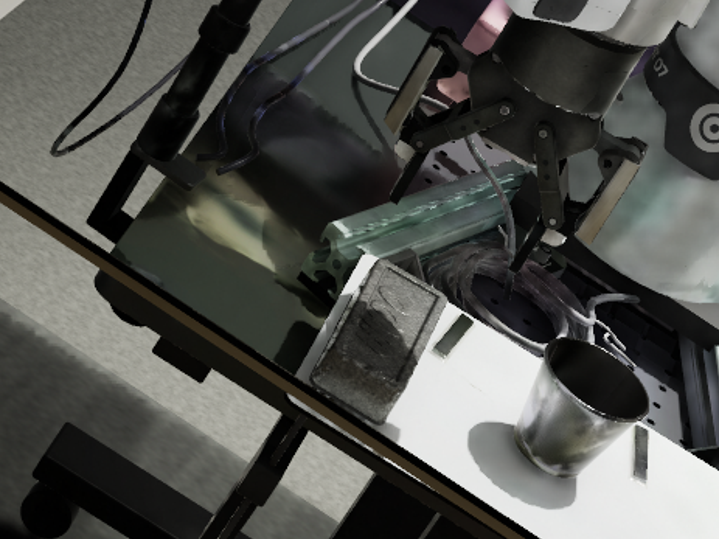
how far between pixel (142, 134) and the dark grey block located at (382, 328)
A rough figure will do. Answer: 0.3 metres
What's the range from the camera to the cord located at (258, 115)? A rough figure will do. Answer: 2.6 metres
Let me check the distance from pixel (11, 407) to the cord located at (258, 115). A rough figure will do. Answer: 1.1 metres
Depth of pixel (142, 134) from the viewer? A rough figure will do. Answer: 2.5 metres
